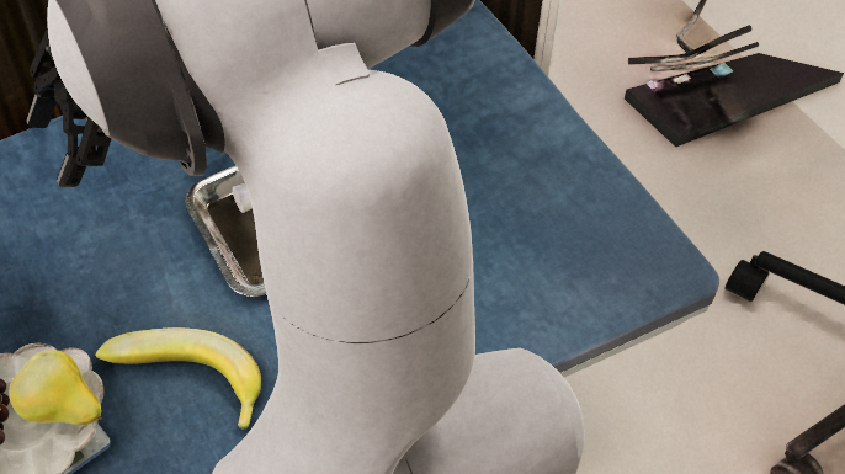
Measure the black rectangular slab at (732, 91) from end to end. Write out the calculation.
Physical size: about 36.0 cm
Endpoints: (646, 119), (814, 66)
Size in the image = sqrt((814 - 646)^2 + (119 - 66)^2) = 176 px
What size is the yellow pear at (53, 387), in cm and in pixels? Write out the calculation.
Physical size: about 7.7 cm
Endpoints: (10, 387), (88, 387)
Size in the image = 88 - 10 = 78 px
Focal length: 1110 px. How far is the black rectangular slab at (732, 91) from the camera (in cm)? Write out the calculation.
Distance = focal length * physical size / size in the image = 1110 * 36.0 / 176 = 227.0 cm
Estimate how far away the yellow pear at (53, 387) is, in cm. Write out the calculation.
Distance = focal length * physical size / size in the image = 1110 * 7.7 / 78 = 109.6 cm
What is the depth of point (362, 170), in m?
0.49
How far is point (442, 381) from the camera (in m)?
0.59
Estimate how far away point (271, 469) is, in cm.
66.1
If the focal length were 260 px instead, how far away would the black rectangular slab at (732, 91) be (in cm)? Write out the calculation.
Distance = focal length * physical size / size in the image = 260 * 36.0 / 176 = 53.2 cm
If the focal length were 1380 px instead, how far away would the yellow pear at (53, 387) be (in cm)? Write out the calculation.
Distance = focal length * physical size / size in the image = 1380 * 7.7 / 78 = 136.2 cm
